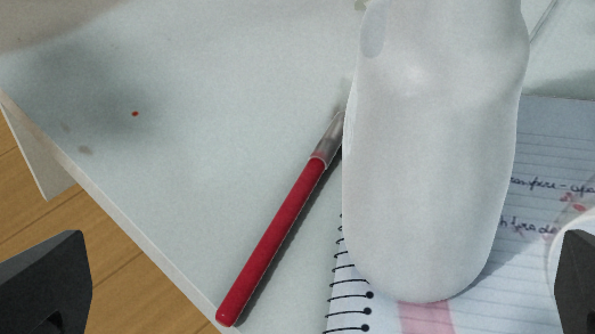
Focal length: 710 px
How far ahead, along the approach direction, is the white spray bottle at (451, 176) from the gripper fingers? Reply in plain English.
Answer: The approach depth from the fingertips to the white spray bottle at (451, 176) is about 12.7 cm.
If the hand keeps moving straight where it points, how far until the fingertips are level with the red cylinder? Reply in plain English.
Answer: The approach depth from the fingertips to the red cylinder is about 20.2 cm.
For the next grasp on the red cylinder, shift left or shift right? Reply in plain English.
Answer: To center on the red cylinder, the arm must translate left.
Can you tell me the distance from the gripper's fingers to the surface at (559, 186)? Reply in plain English.
Answer: Measured at the fingertips, my distance to the surface at (559, 186) is 27.7 cm.
The white spray bottle at (451, 176) is on the left or the right of the end effector? Reply in plain English.
Answer: Aligning the TCP with the white spray bottle at (451, 176) requires a shift to the right.
